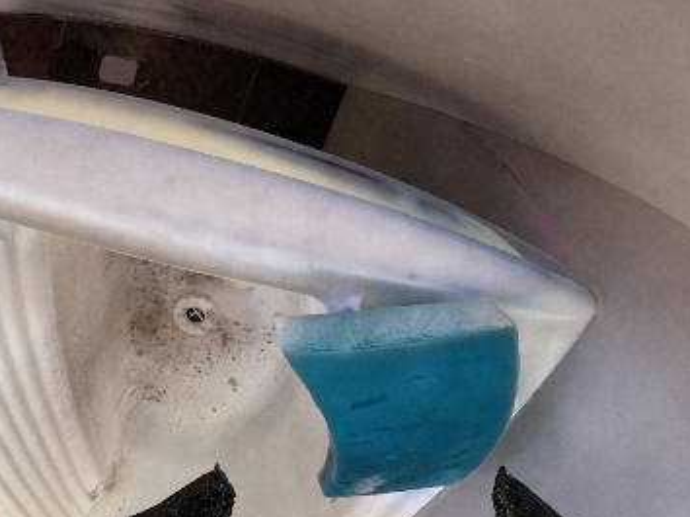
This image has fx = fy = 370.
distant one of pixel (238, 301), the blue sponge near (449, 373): pixel (238, 301)
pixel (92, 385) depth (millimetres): 281
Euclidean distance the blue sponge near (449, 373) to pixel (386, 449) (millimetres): 45
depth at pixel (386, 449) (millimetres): 128
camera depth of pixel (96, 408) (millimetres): 294
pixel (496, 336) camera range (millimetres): 106
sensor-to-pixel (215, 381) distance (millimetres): 456
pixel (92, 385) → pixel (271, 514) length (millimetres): 241
